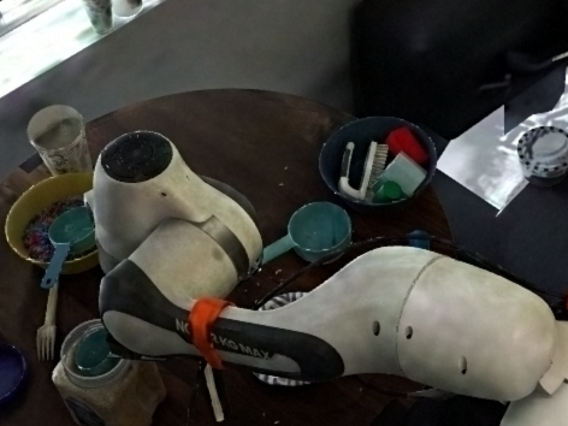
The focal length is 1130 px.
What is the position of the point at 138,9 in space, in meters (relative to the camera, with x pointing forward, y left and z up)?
(2.343, 0.299, 0.421)

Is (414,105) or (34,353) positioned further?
(414,105)

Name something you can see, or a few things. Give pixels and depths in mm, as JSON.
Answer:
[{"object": "patterned container", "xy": [534, 151], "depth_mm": 2643}]

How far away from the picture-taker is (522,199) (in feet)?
8.444

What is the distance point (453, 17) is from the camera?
8.648ft

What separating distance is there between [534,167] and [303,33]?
645 mm

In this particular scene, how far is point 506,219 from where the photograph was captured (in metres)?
2.544

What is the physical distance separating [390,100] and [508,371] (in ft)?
6.432

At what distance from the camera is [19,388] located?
1583 mm

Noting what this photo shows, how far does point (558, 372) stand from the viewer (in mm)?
924

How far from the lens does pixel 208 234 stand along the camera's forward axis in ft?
3.551

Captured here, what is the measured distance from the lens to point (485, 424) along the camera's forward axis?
104.26 inches

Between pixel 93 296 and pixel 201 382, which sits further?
pixel 93 296

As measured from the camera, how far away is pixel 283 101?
73.72 inches

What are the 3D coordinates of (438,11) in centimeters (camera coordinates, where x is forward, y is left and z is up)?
(265.4, -36.5, 47.7)

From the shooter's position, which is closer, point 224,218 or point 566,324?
point 566,324

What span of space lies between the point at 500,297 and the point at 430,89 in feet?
5.780

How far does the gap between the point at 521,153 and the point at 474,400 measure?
600 millimetres
